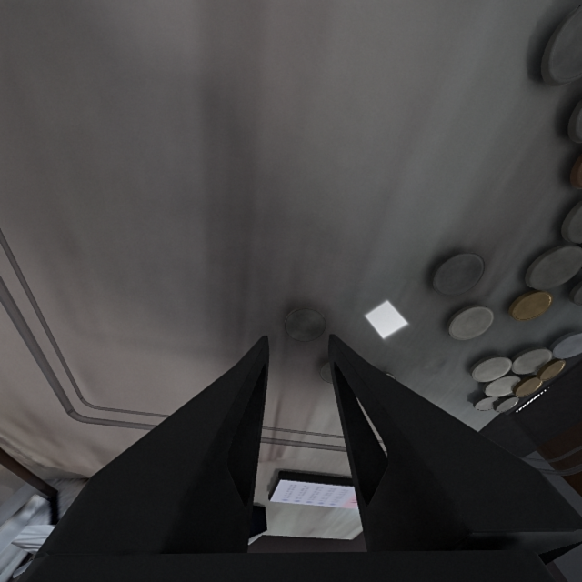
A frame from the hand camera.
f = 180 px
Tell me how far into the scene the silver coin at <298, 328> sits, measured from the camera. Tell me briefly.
Around 10.9 centimetres.
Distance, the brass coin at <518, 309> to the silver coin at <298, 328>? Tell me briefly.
approx 12.7 centimetres
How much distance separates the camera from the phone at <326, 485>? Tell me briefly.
It's 20.8 centimetres away.
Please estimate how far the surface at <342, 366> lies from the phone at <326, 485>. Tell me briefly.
~23.3 centimetres
